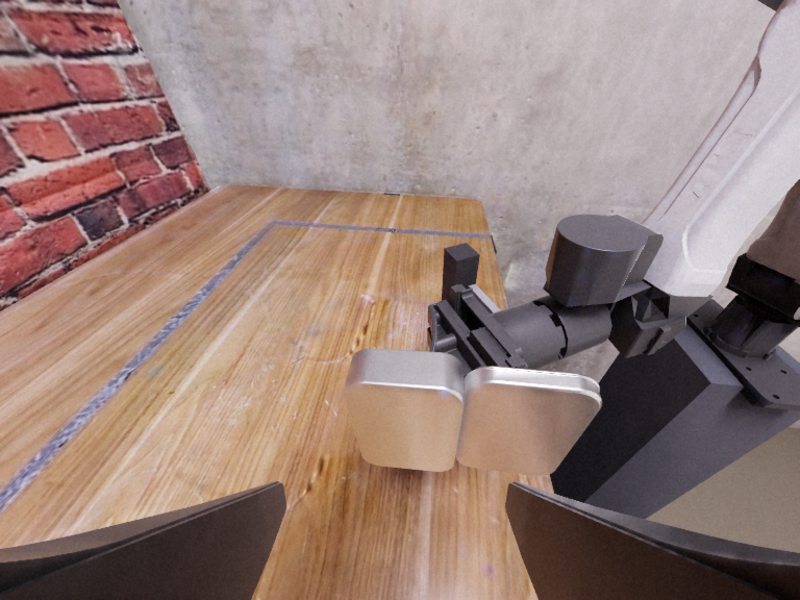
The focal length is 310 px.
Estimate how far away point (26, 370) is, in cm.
36.3
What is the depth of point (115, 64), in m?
0.593
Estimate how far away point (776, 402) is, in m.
0.340
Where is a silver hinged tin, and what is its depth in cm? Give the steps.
Pixel: (394, 409)
Edge pixels: (345, 402), (587, 426)
Apparent span = √((587 − 345)² + (426 − 402)²) = 243 px
Actual span ≈ 11.4 cm
Depth = focal length × actual span / apparent span = 310 × 11.4 / 243 = 14.5 cm
